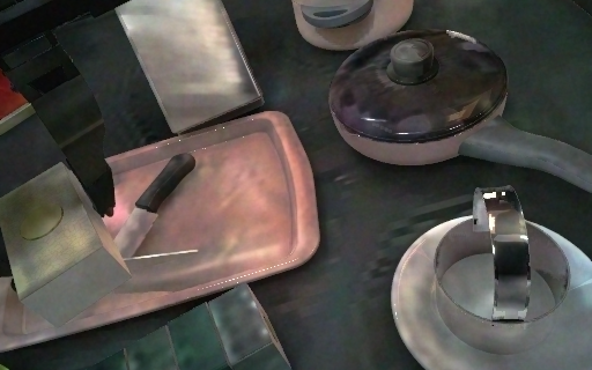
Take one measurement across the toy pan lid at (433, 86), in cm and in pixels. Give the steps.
Physical size ~ 11.0 cm
Edges: (329, 86), (506, 86)
Size in the image = 506 - 329 = 177 px
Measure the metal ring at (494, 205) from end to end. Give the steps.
Physical size ~ 6.3 cm
Edges: (460, 338), (536, 226)
Size in the image = sqrt((536 - 460)**2 + (338 - 226)**2) = 135 px
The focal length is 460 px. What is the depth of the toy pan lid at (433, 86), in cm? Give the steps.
Depth = focal length * physical size / size in the image = 460 * 11.0 / 177 = 28.6 cm
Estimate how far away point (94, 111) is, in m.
0.161
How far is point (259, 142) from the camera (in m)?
0.355
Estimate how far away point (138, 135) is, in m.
0.406
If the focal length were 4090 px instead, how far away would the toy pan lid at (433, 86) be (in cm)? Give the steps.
Depth = focal length * physical size / size in the image = 4090 * 11.0 / 177 = 254.2 cm
